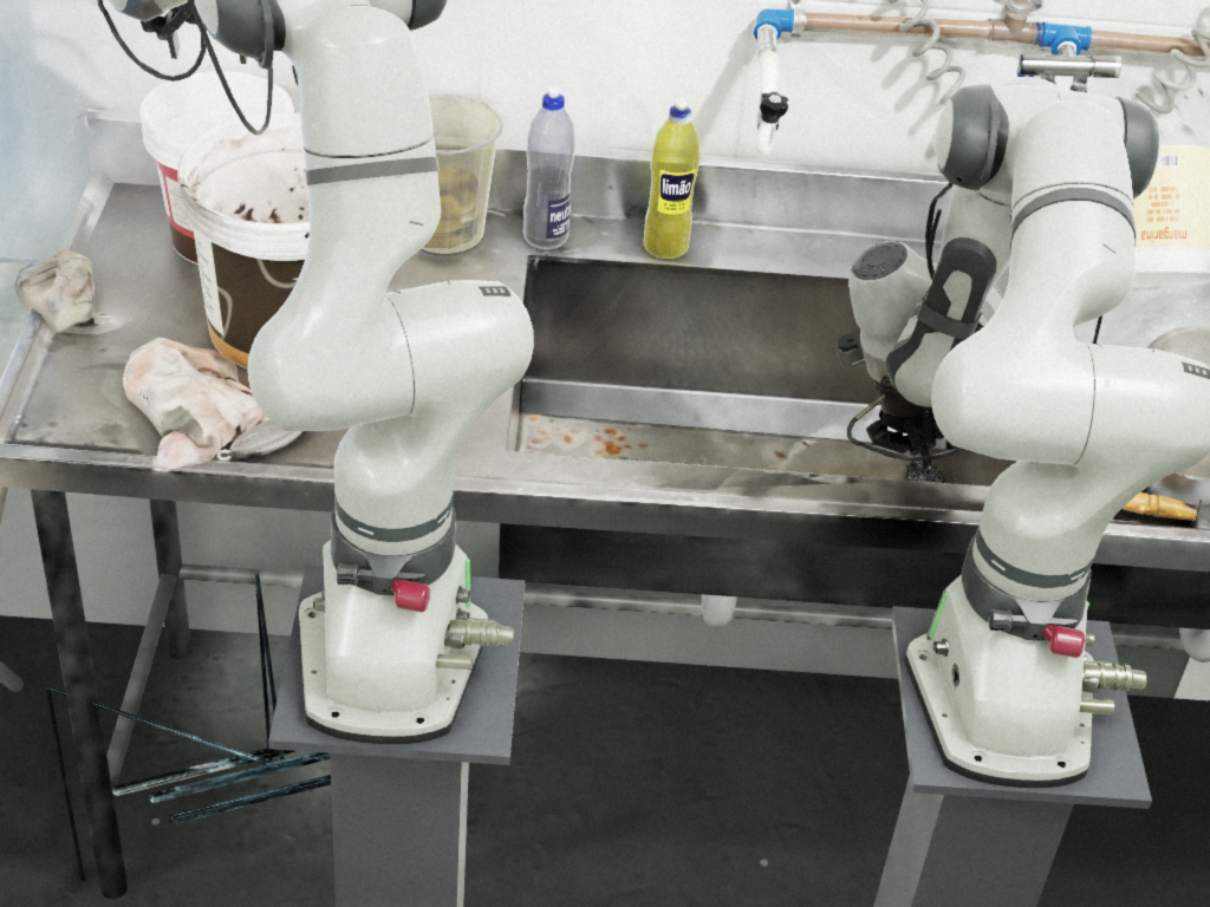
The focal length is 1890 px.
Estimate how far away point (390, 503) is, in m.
1.714
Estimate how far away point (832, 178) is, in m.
2.453
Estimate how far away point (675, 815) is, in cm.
285.2
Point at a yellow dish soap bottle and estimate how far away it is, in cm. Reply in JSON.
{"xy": [669, 207], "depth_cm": 239.1}
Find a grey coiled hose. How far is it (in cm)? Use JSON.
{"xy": [1170, 85], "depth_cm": 227.8}
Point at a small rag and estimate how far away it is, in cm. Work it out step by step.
Position in the image: (50, 287)
Endpoints: (15, 291), (94, 291)
Size in the image = 94 − 15 = 79 px
True size ≈ 9.9 cm
Distance from the camera = focal length × true size / size in the image = 1890 × 9.9 / 79 = 236.8 cm
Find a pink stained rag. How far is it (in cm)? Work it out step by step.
Position in the image: (192, 409)
Endpoints: (149, 418), (236, 366)
Size in the image = √((236 − 149)² + (418 − 366)²) = 101 px
True size ≈ 11.9 cm
Distance from the camera = focal length × true size / size in the image = 1890 × 11.9 / 101 = 222.7 cm
